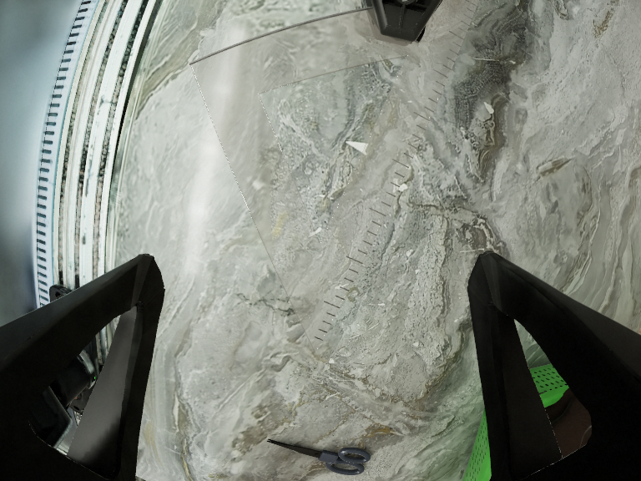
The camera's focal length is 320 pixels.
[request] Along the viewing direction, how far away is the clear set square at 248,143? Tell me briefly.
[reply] About 11.3 cm.
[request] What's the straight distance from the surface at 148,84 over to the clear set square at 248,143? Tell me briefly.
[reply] My estimate is 23.5 cm.
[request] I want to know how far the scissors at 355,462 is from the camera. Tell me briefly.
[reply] 32.7 cm, roughly.
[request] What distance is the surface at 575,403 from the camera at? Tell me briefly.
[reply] The camera is 18.3 cm from the surface at 575,403.
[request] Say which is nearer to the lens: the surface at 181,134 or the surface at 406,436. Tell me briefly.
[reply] The surface at 181,134 is closest.
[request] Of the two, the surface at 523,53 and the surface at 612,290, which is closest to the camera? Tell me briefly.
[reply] the surface at 523,53
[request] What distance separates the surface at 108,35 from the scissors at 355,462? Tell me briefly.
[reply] Close to 56.8 cm.
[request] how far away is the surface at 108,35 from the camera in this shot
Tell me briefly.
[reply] It's roughly 24.8 cm from the lens.
